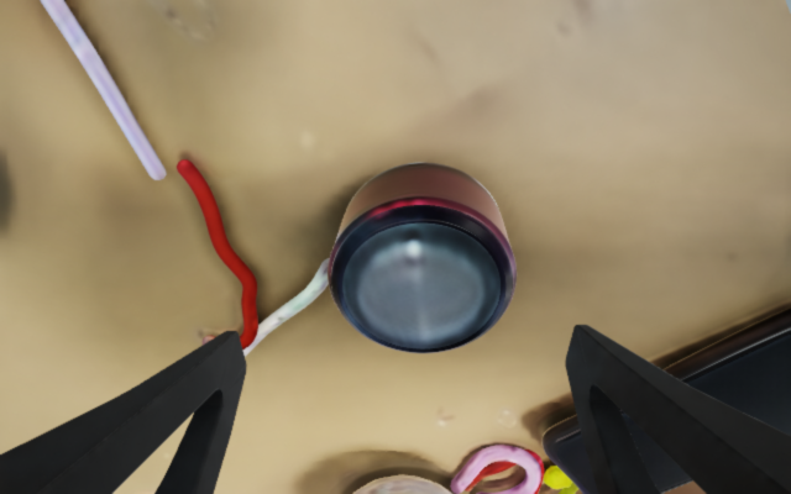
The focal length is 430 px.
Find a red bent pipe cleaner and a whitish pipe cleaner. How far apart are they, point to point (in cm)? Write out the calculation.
Red bent pipe cleaner: at (246, 277), depth ~ 19.5 cm
Whitish pipe cleaner: at (312, 293), depth ~ 19.1 cm
Difference in the image plane ~ 3.2 cm
Depth difference = 19.5 - 19.1 = 0.4 cm
Straight-line distance = sqrt(difference in the image plane**2 + depth difference**2) = sqrt(3.2**2 + 0.4**2) = 3.2 cm
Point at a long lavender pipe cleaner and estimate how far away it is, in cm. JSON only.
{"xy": [143, 148], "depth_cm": 16.9}
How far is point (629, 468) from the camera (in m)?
0.09
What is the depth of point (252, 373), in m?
0.24
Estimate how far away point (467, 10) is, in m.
0.14
